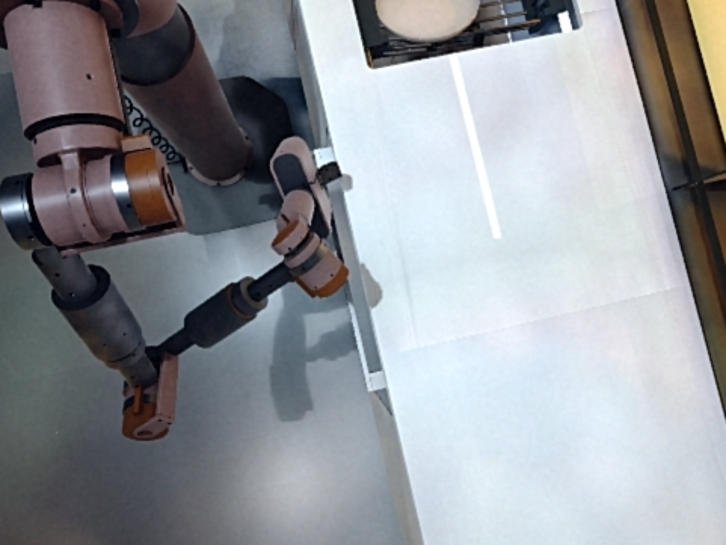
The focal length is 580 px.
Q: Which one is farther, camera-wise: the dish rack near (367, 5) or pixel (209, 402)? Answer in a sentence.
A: I think pixel (209, 402).
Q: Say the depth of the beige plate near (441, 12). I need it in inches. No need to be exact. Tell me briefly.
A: Approximately 43 inches.
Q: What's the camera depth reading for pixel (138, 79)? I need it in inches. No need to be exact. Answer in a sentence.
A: I'd estimate 40 inches.
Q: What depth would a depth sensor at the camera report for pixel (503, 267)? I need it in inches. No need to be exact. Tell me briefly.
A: Approximately 40 inches.
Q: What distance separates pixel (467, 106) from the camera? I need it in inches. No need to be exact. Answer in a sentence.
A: I'd estimate 40 inches.
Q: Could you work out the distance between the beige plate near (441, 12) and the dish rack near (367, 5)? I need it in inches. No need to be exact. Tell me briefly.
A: About 6 inches.
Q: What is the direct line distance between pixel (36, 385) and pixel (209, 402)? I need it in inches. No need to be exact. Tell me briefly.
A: ~20 inches
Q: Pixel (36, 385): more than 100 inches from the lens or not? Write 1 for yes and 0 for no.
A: 0
